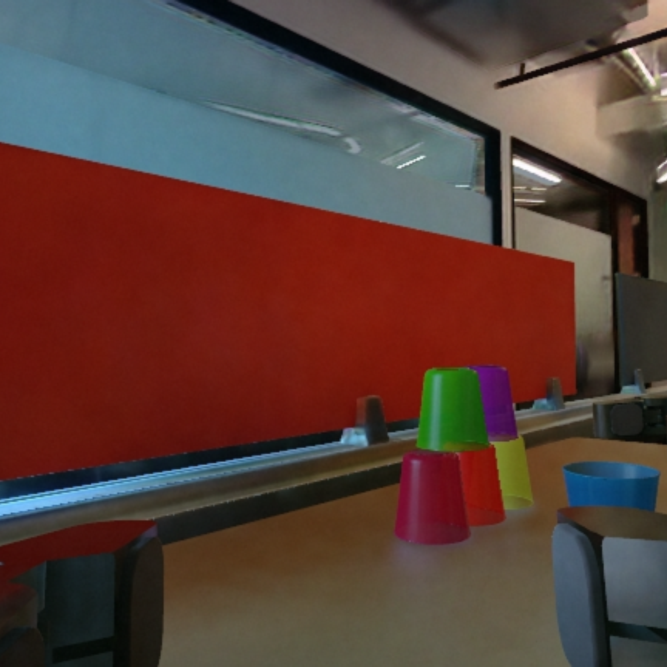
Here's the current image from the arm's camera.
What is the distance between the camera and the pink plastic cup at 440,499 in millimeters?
624 millimetres.
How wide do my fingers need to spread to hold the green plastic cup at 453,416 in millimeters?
64 millimetres.
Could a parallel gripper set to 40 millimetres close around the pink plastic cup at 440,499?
No.
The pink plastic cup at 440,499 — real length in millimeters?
91 millimetres.
